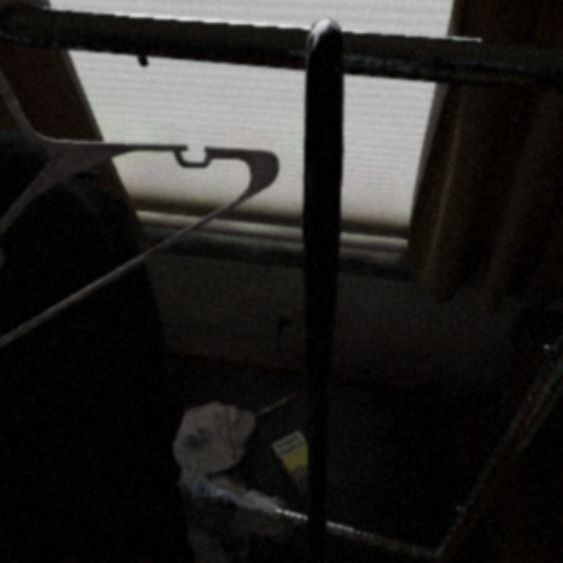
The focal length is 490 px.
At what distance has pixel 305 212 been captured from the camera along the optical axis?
8.9cm

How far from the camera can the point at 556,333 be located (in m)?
1.264

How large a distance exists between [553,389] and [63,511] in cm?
75.5

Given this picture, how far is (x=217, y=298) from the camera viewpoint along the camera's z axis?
1956mm

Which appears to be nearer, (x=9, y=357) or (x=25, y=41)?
(x=25, y=41)

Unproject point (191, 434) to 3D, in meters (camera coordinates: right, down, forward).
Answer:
(-0.247, 0.426, 1.333)

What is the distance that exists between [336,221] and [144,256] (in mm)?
445

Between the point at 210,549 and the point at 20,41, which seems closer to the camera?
the point at 20,41

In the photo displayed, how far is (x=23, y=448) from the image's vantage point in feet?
2.268

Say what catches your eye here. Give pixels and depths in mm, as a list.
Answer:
- clothes rack (460, 62): 271 mm
- glossy black rod (324, 79): 88 mm

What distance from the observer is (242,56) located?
308mm

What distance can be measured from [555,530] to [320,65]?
55.87 inches

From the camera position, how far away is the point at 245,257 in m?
1.712

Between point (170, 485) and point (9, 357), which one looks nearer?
point (9, 357)

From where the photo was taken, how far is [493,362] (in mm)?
1825

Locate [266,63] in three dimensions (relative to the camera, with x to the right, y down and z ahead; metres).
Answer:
(-0.008, -0.125, 0.307)

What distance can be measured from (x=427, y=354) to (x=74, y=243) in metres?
1.579

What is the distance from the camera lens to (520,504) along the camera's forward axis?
3.911 feet
